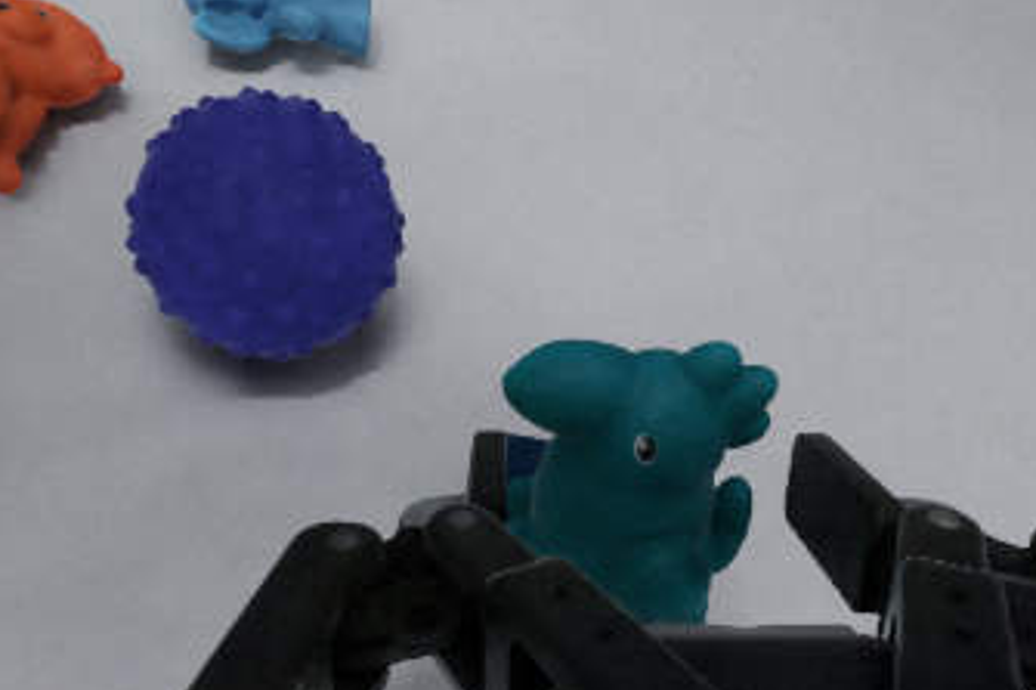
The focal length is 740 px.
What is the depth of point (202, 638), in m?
0.208
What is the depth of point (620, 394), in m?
0.147
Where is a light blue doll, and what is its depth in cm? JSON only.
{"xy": [252, 7], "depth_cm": 33.6}
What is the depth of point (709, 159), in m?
0.401
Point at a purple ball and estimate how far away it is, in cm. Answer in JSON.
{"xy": [242, 242], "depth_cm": 20.5}
